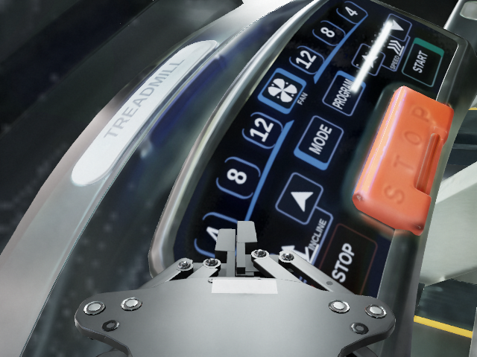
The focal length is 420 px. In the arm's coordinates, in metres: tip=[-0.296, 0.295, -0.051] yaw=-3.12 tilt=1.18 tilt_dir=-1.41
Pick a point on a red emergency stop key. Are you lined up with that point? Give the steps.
Red emergency stop key: at (407, 146)
Spot straight below the gripper: (264, 286)
Gap right in the image ≈ 0.098 m
Gap up in the image ≈ 0.094 m
Image right, in the arm's axes = (cos(yaw), sin(yaw)) = (cos(-3.12), sin(-3.12)) = (-1.000, -0.022)
Image up, in the arm's axes = (-sin(yaw), cos(yaw)) = (0.022, -1.000)
Move = gap right × image right + gap up × image up = 0.098 × (-1.000, -0.022) + 0.094 × (0.022, -1.000) = (-0.096, -0.096) m
New position = tip + move = (-0.296, 0.295) + (-0.096, -0.096) = (-0.392, 0.199) m
Length of the move = √((-0.096)² + (-0.096)²) = 0.136 m
Lined up (within 0.02 m)? 0.136 ≥ 0.02, so no
